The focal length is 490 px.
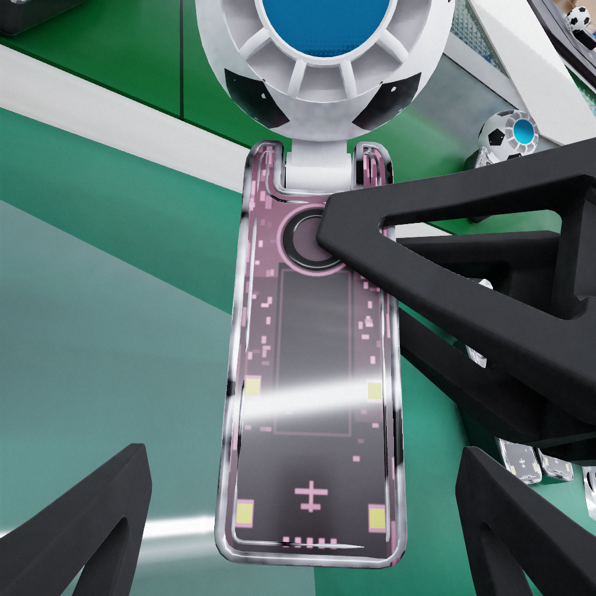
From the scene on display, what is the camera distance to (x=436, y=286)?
0.367ft

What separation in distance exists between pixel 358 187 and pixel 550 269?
71mm

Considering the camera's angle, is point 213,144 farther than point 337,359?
Yes

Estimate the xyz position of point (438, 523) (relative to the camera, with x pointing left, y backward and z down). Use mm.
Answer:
(-86, -299, 139)

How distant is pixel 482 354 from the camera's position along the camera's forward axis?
11.3cm

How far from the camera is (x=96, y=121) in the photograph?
10.71 inches

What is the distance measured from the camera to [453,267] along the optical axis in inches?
6.20

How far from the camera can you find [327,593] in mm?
235

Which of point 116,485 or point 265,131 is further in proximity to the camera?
point 265,131

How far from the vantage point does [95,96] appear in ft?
0.916

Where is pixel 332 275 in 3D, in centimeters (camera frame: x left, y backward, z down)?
(-0.9, -12.3, -0.6)

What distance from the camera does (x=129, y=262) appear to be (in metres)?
0.247

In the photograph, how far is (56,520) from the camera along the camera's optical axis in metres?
0.074

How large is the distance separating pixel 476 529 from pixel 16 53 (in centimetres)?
30.3

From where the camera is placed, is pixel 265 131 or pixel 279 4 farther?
pixel 265 131

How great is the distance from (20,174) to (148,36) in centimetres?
15.9

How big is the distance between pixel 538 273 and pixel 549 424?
1.88 inches
